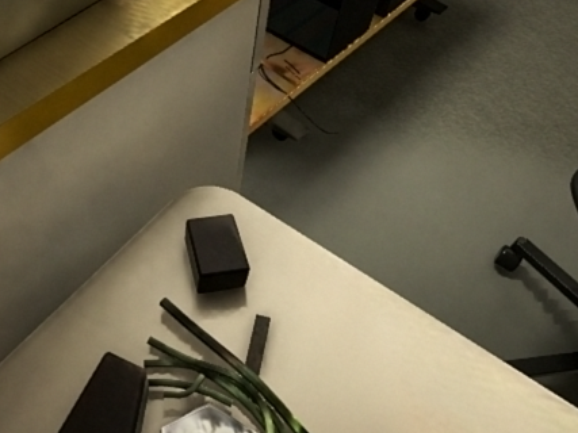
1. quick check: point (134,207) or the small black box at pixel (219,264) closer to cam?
The small black box at pixel (219,264).
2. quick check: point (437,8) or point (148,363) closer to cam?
Point (148,363).
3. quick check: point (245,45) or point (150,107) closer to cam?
Point (150,107).
